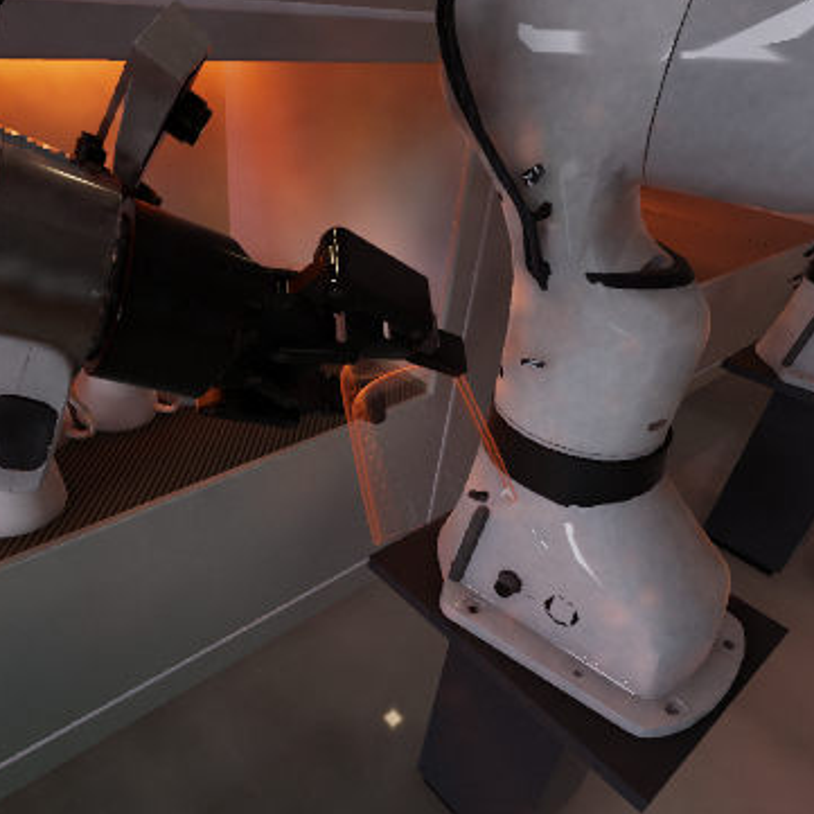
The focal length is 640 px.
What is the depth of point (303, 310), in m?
0.271
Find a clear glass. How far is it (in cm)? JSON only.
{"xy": [397, 429], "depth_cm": 31.1}
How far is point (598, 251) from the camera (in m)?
0.330
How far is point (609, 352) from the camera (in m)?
0.341
